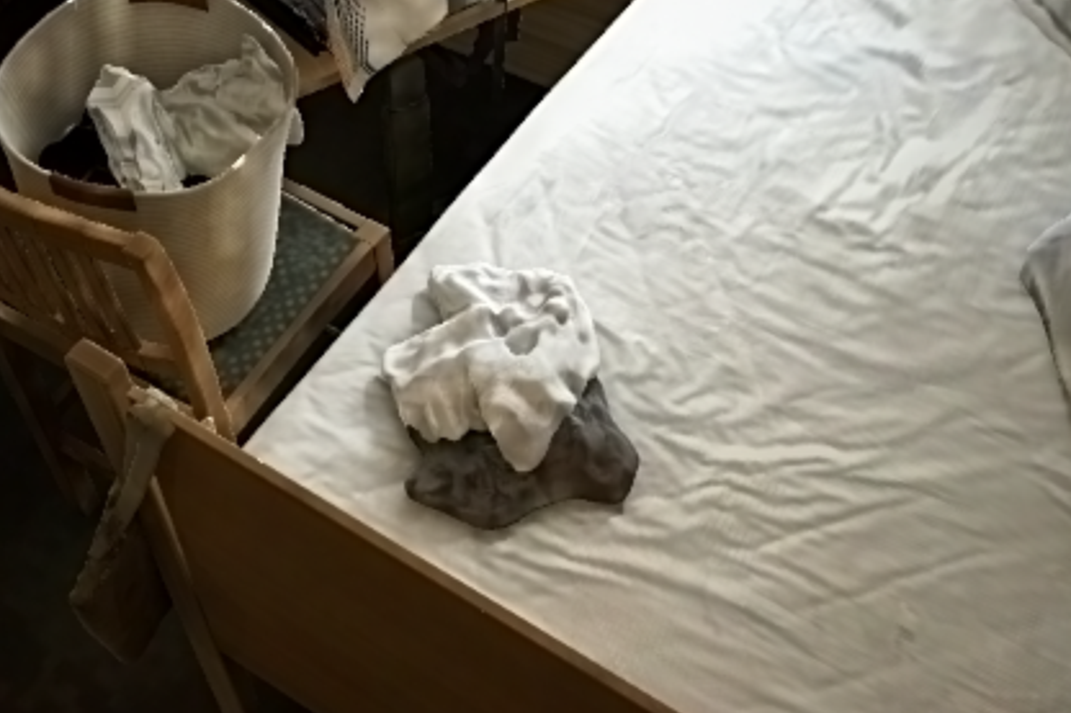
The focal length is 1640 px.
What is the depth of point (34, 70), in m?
2.350
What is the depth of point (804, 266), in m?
2.432
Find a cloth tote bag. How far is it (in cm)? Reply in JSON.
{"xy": [132, 613], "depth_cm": 238.2}
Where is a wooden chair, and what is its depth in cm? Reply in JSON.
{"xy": [19, 287], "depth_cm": 234.2}
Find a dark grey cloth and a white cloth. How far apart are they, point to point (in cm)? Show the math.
Dark grey cloth: at (474, 469), depth ~ 226.1 cm
White cloth: at (493, 361), depth ~ 226.6 cm
Difference across the image ~ 15.2 cm
Depth difference = 226.6 - 226.1 = 0.5 cm
Straight-line distance = sqrt(difference across the image**2 + depth difference**2) = sqrt(15.2**2 + 0.5**2) = 15.2 cm
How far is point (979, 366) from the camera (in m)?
2.326
